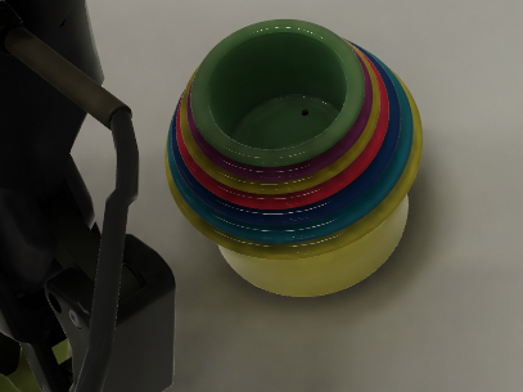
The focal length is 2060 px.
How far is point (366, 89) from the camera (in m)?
0.649
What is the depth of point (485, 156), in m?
0.718
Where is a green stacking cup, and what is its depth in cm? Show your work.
Pixel: (243, 125)
Edges: (190, 93), (364, 93)
Apparent span = 364 − 190 = 174 px
True span ≈ 5.5 cm
Depth = focal length × true span / apparent span = 2060 × 5.5 / 174 = 65.1 cm
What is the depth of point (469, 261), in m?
0.696
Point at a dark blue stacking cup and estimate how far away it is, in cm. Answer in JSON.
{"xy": [242, 213], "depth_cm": 64.7}
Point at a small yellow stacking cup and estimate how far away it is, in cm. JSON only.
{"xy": [212, 169], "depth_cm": 64.5}
